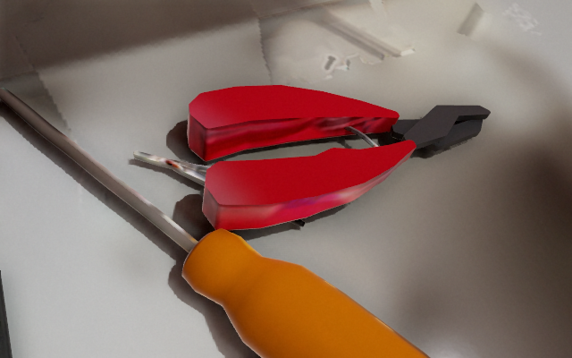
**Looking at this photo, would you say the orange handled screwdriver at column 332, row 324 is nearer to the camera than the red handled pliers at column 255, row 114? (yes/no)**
Yes.

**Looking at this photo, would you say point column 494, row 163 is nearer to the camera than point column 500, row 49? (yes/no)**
Yes.

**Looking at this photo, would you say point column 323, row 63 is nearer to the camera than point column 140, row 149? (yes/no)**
No.

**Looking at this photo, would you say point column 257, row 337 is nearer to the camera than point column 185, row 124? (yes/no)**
Yes.

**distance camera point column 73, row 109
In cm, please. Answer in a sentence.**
The picture puts point column 73, row 109 at a depth of 18.9 cm.

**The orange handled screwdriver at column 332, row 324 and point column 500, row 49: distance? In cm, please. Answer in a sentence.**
The Euclidean distance from the orange handled screwdriver at column 332, row 324 to point column 500, row 49 measures 17.2 cm.

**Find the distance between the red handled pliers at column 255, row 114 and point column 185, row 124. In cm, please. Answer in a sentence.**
The vector from the red handled pliers at column 255, row 114 to point column 185, row 124 has a length of 3.3 cm.

